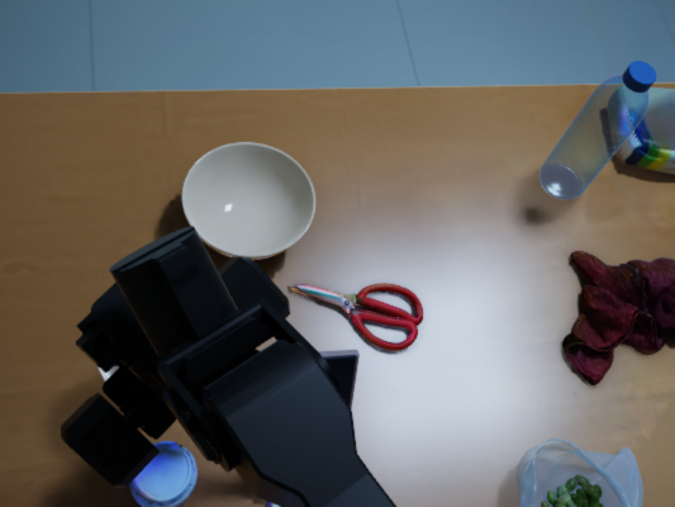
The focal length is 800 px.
| the surface at <33, 346> range from camera (centimeters) | 81.7 |
| the surface at <408, 399> depth (from camera) (centimeters) | 85.6 |
| range the china rice bowl @ <238, 181> to the clear water bottle @ <584, 147> (centimeters) | 40.1 |
| front-most of the red scissors @ <405, 321>, the surface at <305, 436> | surface at <305, 436> |
| the clear water bottle @ <584, 147> distance from lens (centimeters) | 91.7 |
